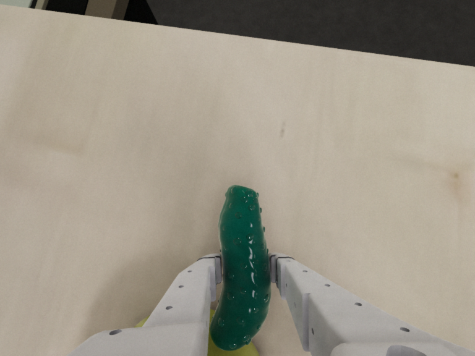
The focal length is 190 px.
Q: What does the green cucumber measure across?
A: 2.1 cm
Q: How long is it, the green cucumber?
A: 6.4 cm
Q: Camera-to-green cucumber range?
A: 7.6 cm
